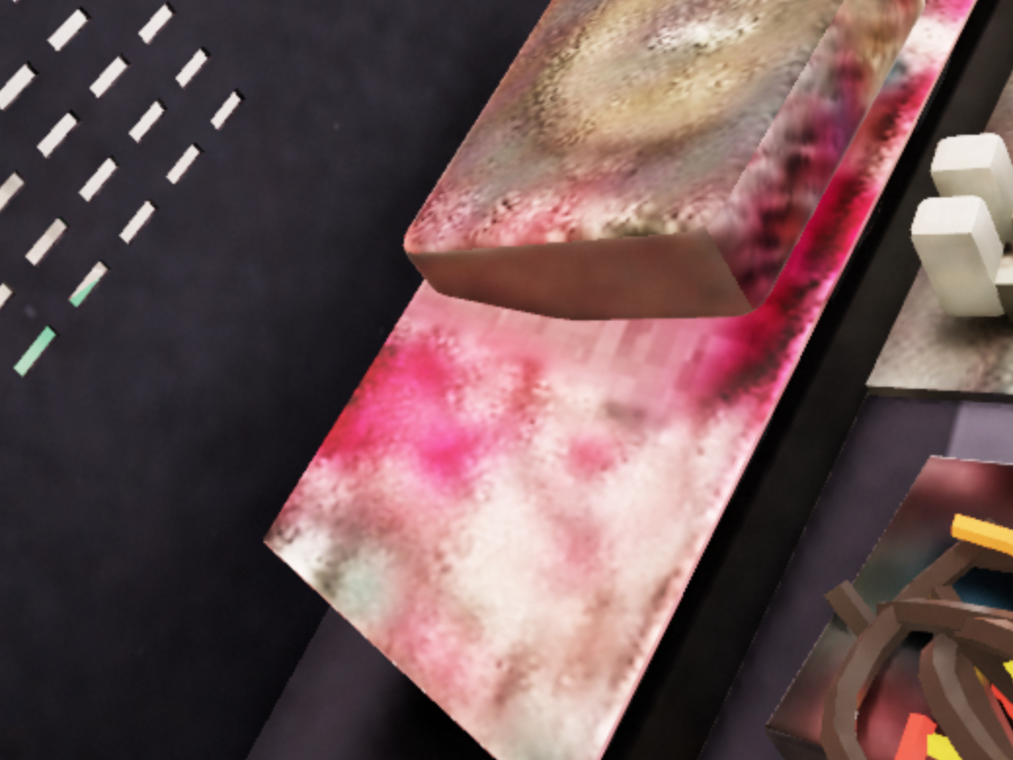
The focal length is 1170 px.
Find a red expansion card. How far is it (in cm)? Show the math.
Position in the image: (750, 65)
Edges: (455, 156), (880, 353)
Apparent size = √((880 − 455)² + (353 − 156)²) = 468 px
Actual size ≈ 6.0 cm
Depth = focal length × actual size / apparent size = 1170 × 6.0 / 468 = 15.0 cm
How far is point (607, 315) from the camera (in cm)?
14.2
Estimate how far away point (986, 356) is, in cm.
14.2
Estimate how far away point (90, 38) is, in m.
0.15
